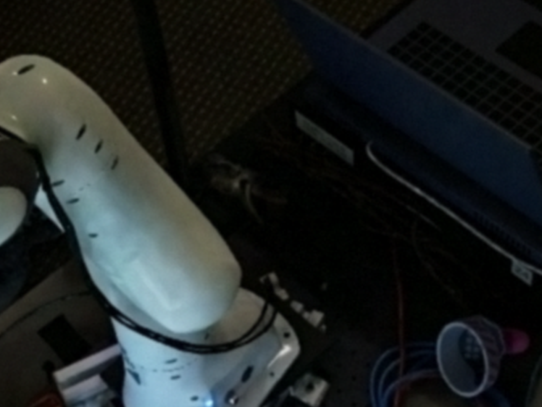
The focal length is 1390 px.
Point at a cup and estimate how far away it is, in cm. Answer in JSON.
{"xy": [483, 348], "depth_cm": 159.7}
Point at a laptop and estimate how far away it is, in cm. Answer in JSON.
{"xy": [520, 130], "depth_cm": 174.4}
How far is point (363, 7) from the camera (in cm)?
303.5
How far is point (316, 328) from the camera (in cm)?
168.9
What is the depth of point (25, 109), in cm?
116.1
